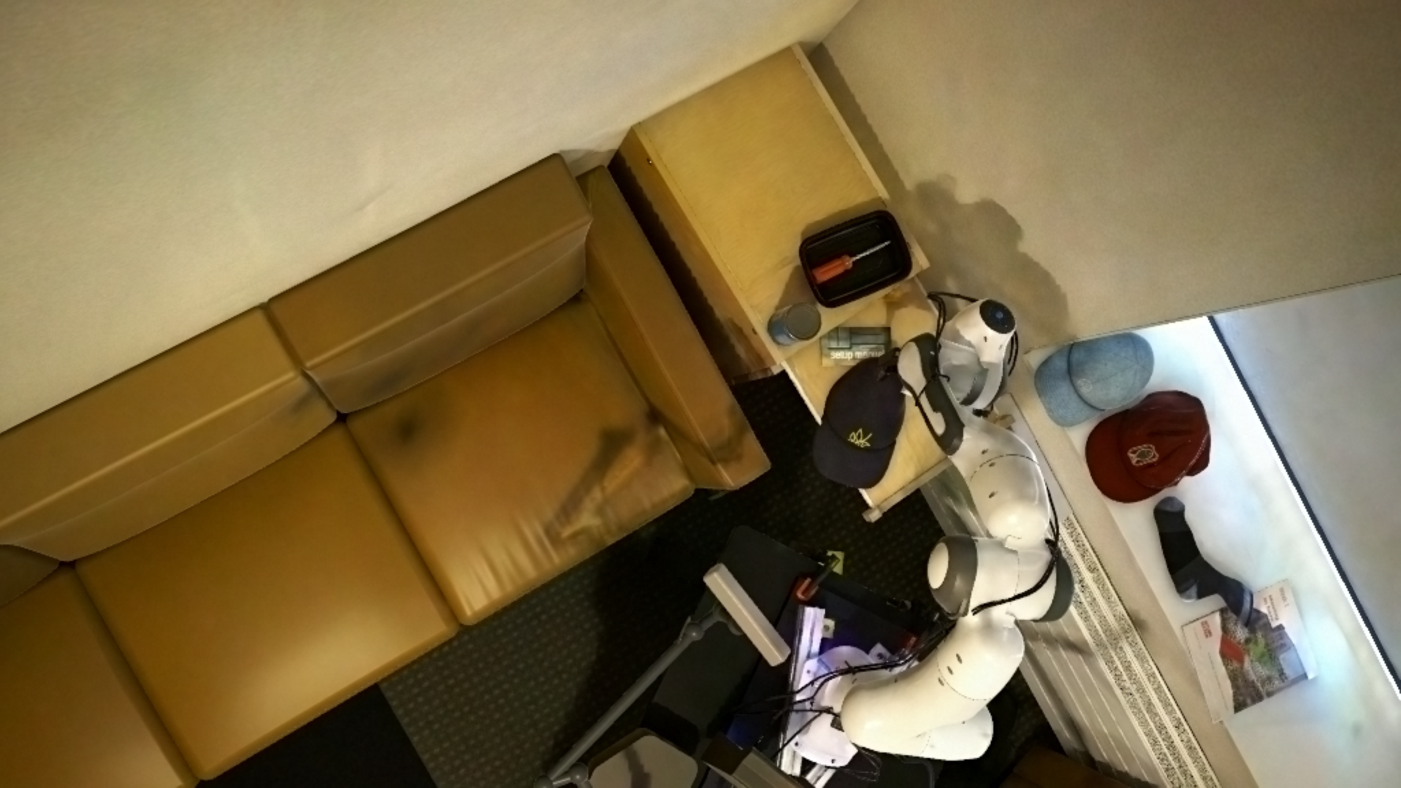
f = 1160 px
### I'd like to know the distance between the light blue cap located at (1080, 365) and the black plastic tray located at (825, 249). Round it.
0.6 metres.

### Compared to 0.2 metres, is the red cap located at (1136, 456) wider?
Yep.

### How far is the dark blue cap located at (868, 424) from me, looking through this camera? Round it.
2.3 metres.

